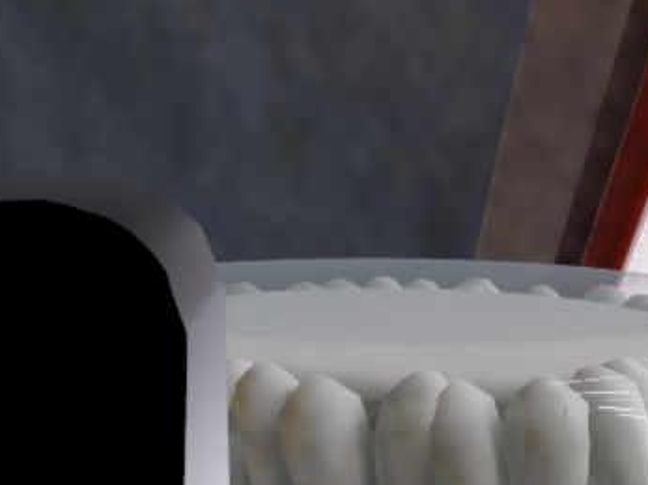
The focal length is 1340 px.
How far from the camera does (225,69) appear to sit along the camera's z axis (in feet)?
1.004

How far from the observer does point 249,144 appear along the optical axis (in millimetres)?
317

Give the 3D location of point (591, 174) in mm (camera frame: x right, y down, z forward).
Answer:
(38, -10, 188)

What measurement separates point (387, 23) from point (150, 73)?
100 mm

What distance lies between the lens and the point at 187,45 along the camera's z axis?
12.31 inches

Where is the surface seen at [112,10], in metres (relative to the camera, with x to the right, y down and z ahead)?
(-0.052, -0.057, 0.331)

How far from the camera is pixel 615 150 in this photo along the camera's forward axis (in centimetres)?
18.9

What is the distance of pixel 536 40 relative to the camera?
177mm

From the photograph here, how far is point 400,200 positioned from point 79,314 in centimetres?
26.3

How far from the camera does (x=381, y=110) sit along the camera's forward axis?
0.880ft

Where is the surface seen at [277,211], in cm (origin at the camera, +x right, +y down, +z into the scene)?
(-1.1, -0.8, 32.5)

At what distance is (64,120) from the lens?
15.39 inches

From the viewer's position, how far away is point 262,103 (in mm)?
302

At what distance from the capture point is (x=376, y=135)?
0.901 ft
